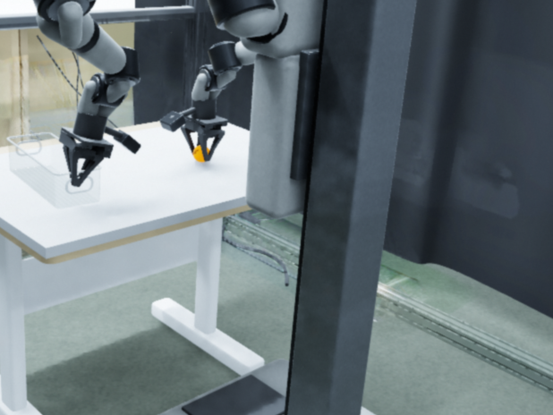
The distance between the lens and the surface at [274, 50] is 1.30 m.
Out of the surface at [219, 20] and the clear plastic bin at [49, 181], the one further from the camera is the clear plastic bin at [49, 181].
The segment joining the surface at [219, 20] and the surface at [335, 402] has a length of 0.70 m.
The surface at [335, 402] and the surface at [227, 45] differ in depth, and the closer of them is the surface at [335, 402].
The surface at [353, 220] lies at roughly 1.32 m from the camera.
